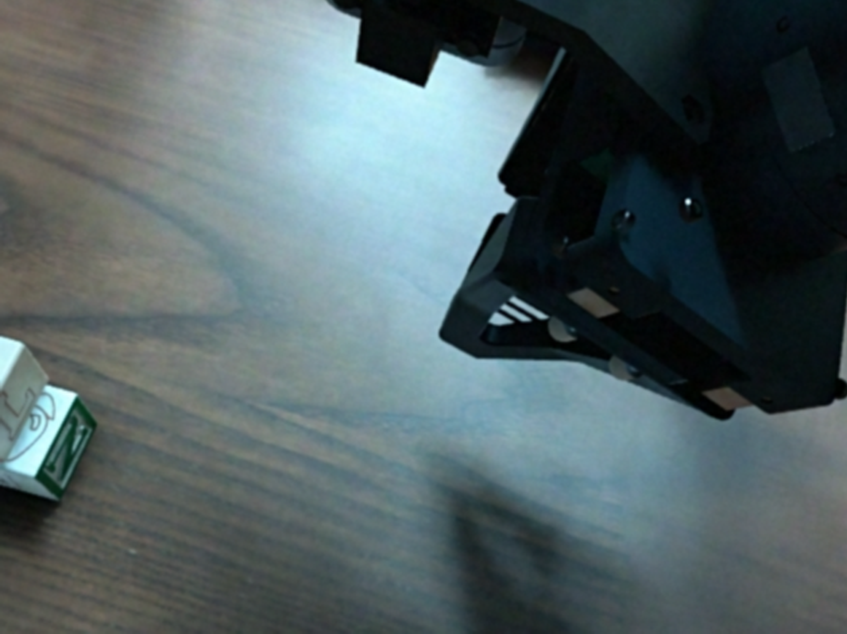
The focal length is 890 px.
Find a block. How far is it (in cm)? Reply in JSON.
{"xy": [58, 458], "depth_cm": 29.1}
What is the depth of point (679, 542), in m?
0.330
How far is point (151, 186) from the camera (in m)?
0.359
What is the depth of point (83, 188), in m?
0.354
